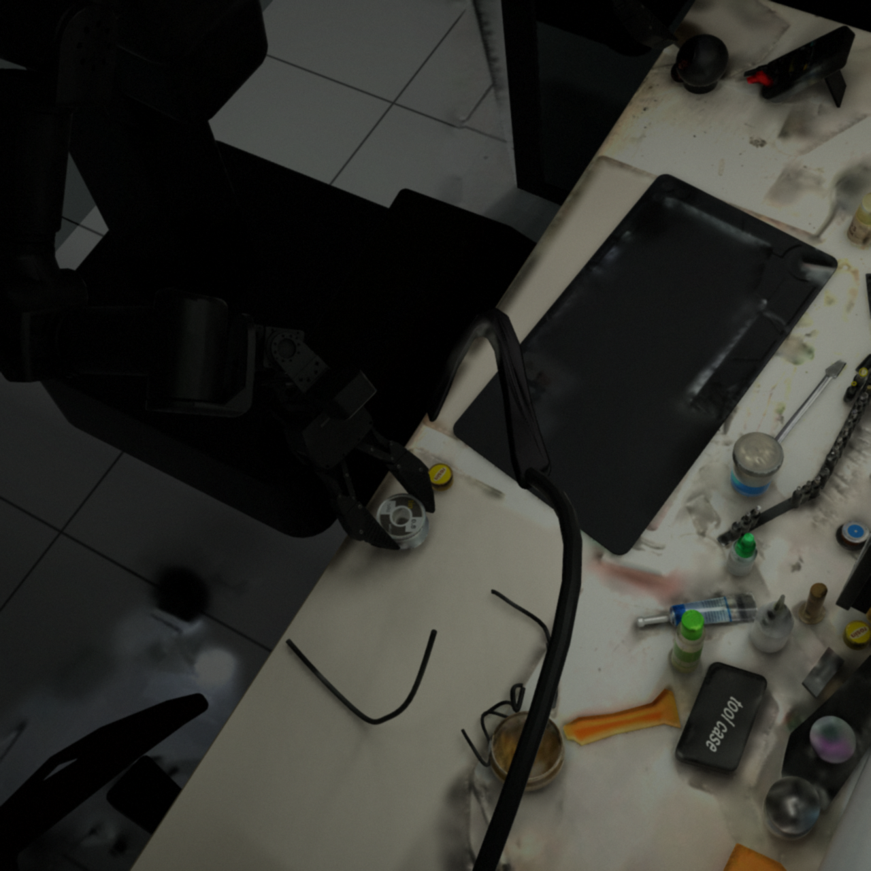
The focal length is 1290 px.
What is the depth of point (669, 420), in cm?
153.4
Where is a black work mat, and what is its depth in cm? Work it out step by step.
Location: (680, 296)
Opposite edges: (565, 289), (731, 411)
Apparent size = √((731 − 565)² + (411 − 289)²) = 206 px
Real size ≈ 26.5 cm
Distance = focal length × real size ÷ apparent size = 1290 × 26.5 ÷ 206 = 165.9 cm
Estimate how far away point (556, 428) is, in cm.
154.4
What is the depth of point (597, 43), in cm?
227.4
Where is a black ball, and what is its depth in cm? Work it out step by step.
Location: (706, 62)
Opposite edges: (687, 90), (714, 36)
Apparent size = √((714 − 687)² + (90 − 36)²) = 60 px
Real size ≈ 8.0 cm
Distance = focal length × real size ÷ apparent size = 1290 × 8.0 ÷ 60 = 172.0 cm
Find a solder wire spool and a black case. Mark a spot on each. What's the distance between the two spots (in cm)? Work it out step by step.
Solder wire spool: pixel (399, 507), depth ≈ 146.2 cm
Black case: pixel (736, 703), depth ≈ 134.5 cm
Offset across the image ≈ 40.4 cm
Depth offset = 146.2 − 134.5 = 11.7 cm
Total distance = √(offset across the image² + depth offset²) = √(40.4² + 11.7²) = 42.1 cm
